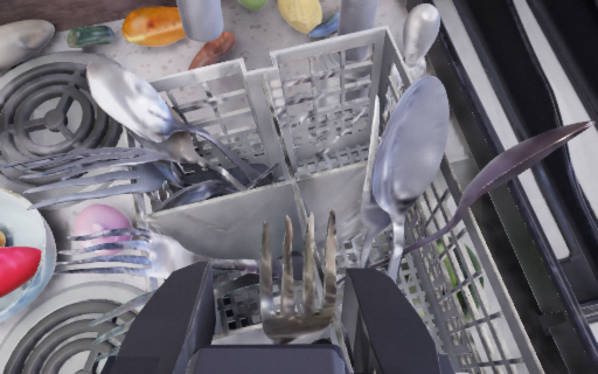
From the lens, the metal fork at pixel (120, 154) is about 7.3 inches away.
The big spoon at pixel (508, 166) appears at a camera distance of 6.3 inches.
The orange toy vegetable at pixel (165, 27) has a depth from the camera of 14.1 inches.
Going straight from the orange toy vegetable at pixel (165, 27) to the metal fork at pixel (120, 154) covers 8.1 inches.
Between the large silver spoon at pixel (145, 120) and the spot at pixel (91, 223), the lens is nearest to the large silver spoon at pixel (145, 120).
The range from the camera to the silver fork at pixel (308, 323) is 7.4 inches.
